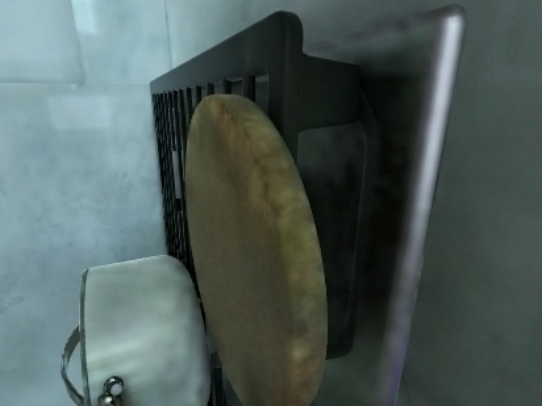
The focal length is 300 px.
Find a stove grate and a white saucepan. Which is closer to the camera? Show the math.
Stove grate: pixel (336, 87), depth ≈ 12.7 cm
White saucepan: pixel (137, 402), depth ≈ 27.2 cm
Comparison: 12.7 < 27.2
Answer: stove grate
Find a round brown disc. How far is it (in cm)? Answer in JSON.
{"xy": [233, 206], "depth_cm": 14.2}
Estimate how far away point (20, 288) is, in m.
0.583
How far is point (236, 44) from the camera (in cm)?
15.2
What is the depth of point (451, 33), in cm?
9.7
